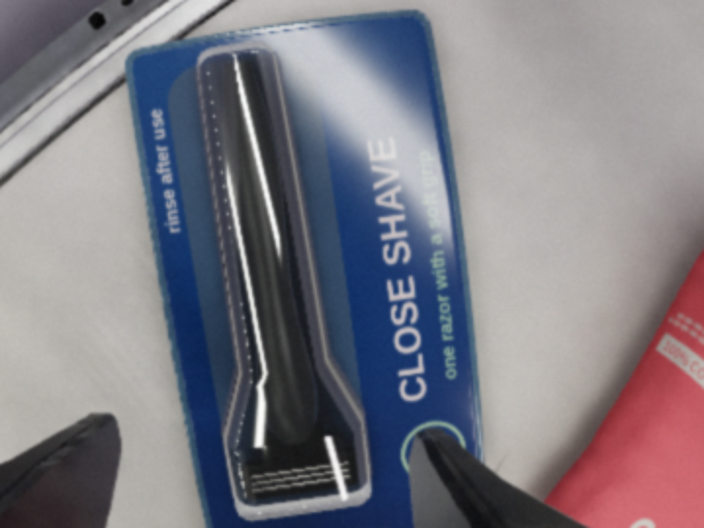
Q1. How far is the blue flat package at pixel (284, 208) from where the picture was taken?
A) 6 cm B) 38 cm C) 21 cm D) 11 cm
A1. C) 21 cm

Q2. How far away does the spot at pixel (141, 38) sit from the point where this was shot?
A) 24 cm B) 14 cm
A2. A) 24 cm

Q3. how far is the blue flat package at pixel (284, 208) from the spot at pixel (358, 61) in real life
A) 11 cm B) 6 cm
A3. B) 6 cm

Q4. Range to the spot at pixel (321, 40)?
A) 22 cm B) 12 cm
A4. A) 22 cm

Q5. What is the true 3D distance from the spot at pixel (141, 38) to the spot at pixel (184, 421)?
A) 14 cm B) 8 cm
A5. A) 14 cm

Q6. What's the depth to the spot at pixel (358, 61)?
A) 12 cm B) 23 cm
A6. B) 23 cm

